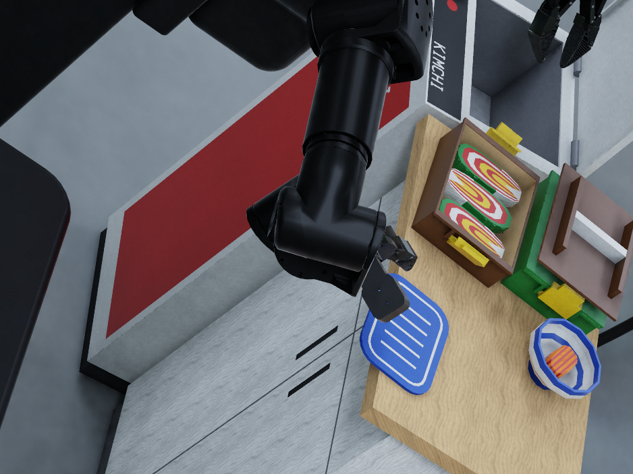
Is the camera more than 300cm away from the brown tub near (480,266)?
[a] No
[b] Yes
[b] Yes
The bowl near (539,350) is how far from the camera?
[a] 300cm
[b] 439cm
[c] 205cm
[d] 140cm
[b] 439cm
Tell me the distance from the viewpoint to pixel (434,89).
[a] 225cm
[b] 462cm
[b] 462cm
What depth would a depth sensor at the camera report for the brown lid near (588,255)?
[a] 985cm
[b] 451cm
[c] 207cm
[b] 451cm
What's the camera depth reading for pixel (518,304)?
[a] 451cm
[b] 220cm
[a] 451cm
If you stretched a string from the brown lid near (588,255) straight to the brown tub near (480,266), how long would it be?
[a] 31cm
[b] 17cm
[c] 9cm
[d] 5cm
[b] 17cm
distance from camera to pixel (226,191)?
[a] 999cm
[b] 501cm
[b] 501cm
